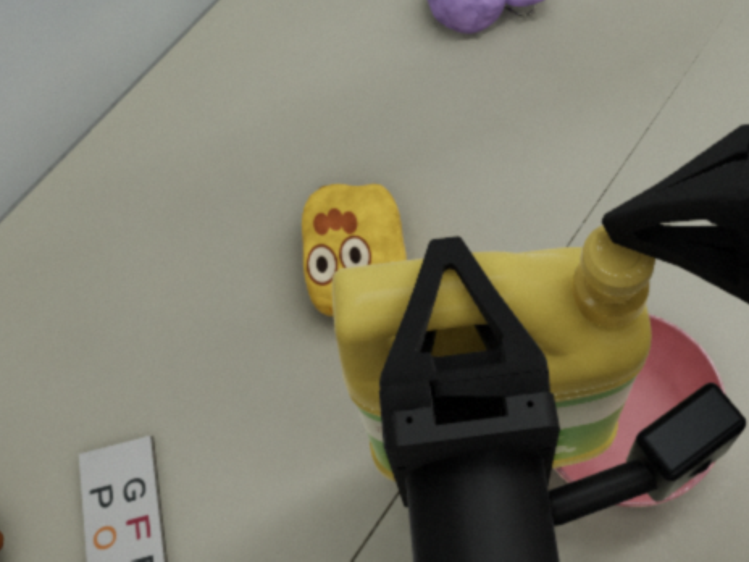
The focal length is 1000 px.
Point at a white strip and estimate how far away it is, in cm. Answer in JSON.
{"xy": [117, 506], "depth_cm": 69.0}
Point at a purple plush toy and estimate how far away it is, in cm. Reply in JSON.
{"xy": [459, 0], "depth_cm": 84.9}
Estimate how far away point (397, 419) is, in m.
0.367
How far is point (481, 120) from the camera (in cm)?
83.9
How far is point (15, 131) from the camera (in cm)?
77.0
